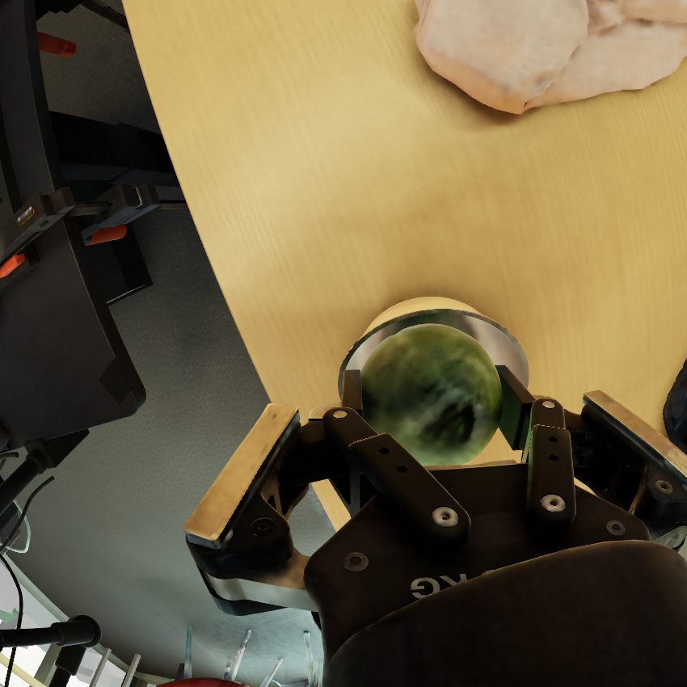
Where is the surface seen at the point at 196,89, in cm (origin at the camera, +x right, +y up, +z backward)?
(-8.7, 15.4, -18.3)

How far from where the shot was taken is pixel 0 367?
259 mm

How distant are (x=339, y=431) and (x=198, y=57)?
22.8 cm

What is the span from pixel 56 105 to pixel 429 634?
55.65 inches

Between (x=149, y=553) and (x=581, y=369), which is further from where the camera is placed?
(x=149, y=553)

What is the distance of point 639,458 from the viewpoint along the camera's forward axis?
8.7cm

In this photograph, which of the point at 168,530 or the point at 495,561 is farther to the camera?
the point at 168,530

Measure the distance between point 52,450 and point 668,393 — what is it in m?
0.56

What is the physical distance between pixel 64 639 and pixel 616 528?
408 millimetres

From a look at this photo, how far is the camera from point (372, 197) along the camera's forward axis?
0.668 ft

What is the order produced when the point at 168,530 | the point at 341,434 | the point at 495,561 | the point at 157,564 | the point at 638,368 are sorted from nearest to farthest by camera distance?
the point at 495,561
the point at 341,434
the point at 638,368
the point at 168,530
the point at 157,564

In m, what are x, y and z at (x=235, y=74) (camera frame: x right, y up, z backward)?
(-0.062, 0.159, -0.180)

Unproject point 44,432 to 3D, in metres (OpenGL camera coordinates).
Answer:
(-0.288, -0.080, -0.280)

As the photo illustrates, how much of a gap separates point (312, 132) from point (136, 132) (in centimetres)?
42.6

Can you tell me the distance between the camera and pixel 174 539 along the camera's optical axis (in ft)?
4.44

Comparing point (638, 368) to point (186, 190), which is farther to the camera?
point (638, 368)

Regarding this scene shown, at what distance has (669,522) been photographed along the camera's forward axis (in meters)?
0.07

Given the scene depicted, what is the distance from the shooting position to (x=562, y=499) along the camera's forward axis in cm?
7.1

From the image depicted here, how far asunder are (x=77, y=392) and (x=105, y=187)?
836 millimetres

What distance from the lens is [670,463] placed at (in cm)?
7.5

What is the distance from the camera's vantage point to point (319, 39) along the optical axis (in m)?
0.17

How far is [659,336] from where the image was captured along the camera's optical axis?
21.8 centimetres

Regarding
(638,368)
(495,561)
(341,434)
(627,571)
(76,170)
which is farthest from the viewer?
(76,170)
